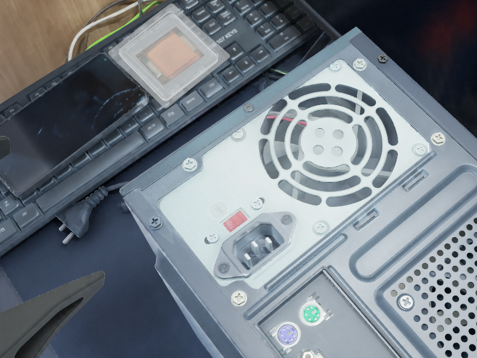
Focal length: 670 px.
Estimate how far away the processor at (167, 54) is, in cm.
69.5
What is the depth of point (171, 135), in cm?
67.0
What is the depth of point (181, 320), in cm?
60.7
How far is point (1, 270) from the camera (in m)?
0.63
